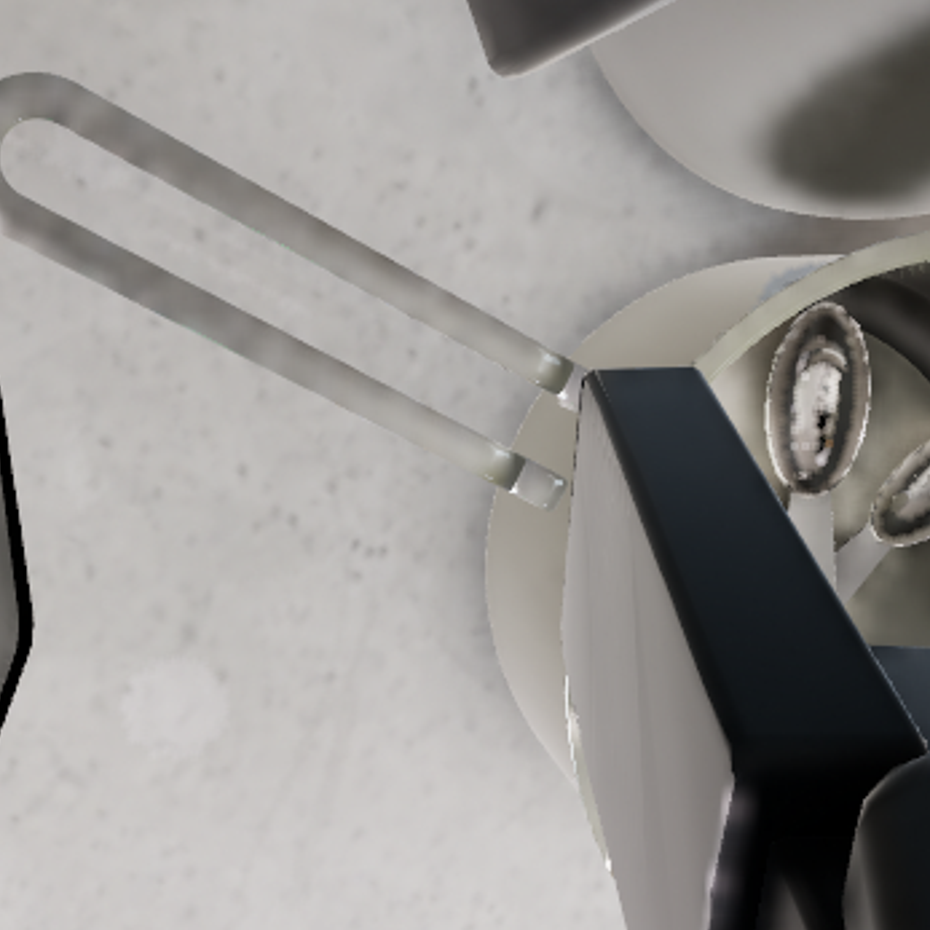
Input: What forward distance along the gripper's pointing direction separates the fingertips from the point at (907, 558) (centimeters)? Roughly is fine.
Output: 23 centimeters
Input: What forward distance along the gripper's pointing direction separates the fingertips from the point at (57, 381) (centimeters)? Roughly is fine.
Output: 22 centimeters
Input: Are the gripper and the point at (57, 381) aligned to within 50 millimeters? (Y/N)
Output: N
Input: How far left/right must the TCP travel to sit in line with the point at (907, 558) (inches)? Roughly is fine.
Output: 6 inches to the right
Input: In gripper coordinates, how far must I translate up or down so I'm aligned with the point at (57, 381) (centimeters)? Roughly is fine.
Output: 9 centimeters down
